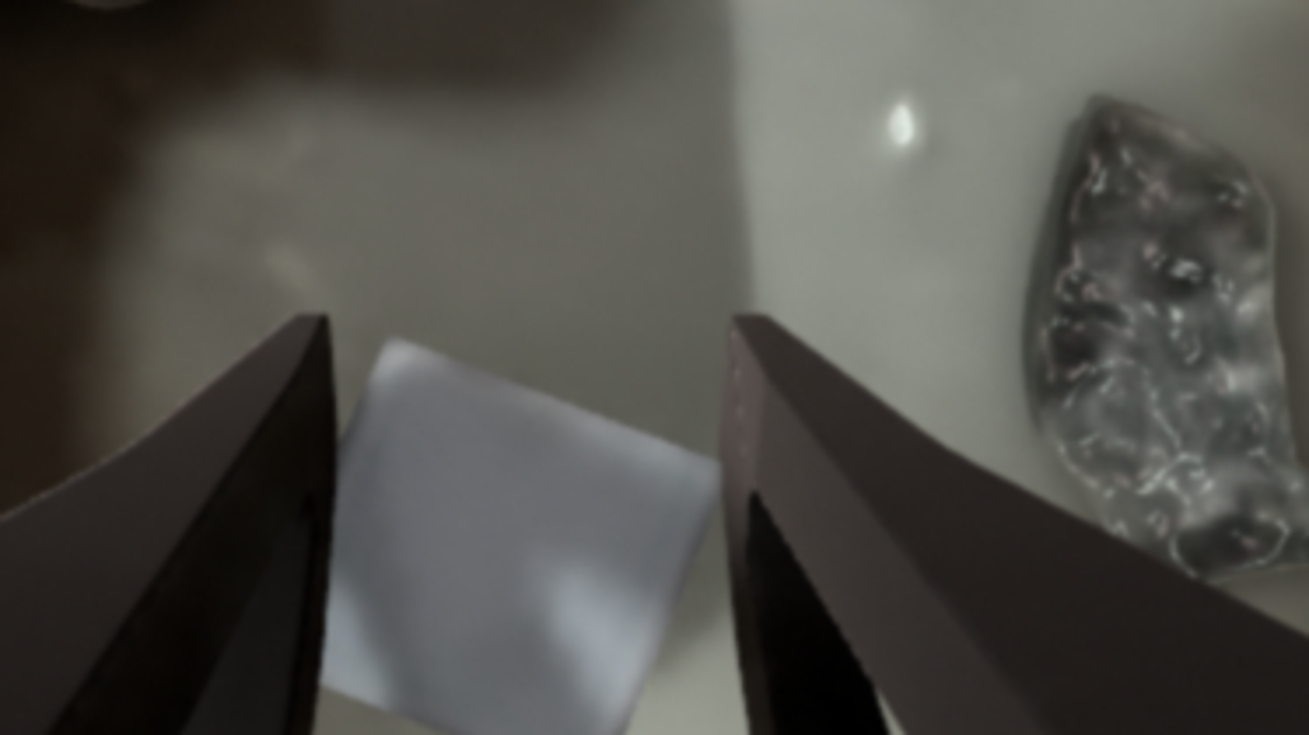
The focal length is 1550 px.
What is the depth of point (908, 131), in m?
0.212
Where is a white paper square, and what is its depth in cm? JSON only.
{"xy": [502, 505], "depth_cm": 12.6}
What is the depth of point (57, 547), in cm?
7.4
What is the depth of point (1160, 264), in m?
0.200
